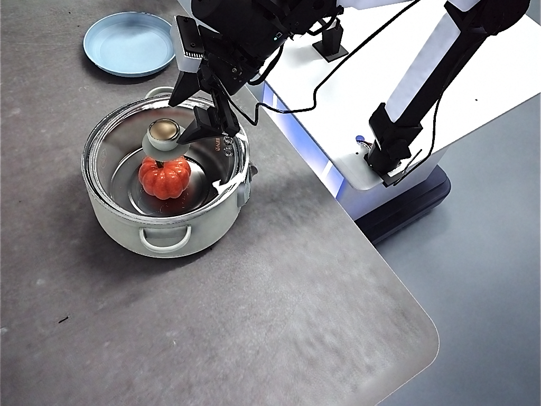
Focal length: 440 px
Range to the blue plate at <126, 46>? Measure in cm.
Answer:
96.1 cm
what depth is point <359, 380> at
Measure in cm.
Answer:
65.5 cm
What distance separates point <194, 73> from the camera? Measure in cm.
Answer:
60.1 cm
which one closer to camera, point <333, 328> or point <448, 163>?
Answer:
point <333, 328>
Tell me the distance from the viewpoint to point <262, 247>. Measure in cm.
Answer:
75.1 cm
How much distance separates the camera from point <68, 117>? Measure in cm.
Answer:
85.1 cm
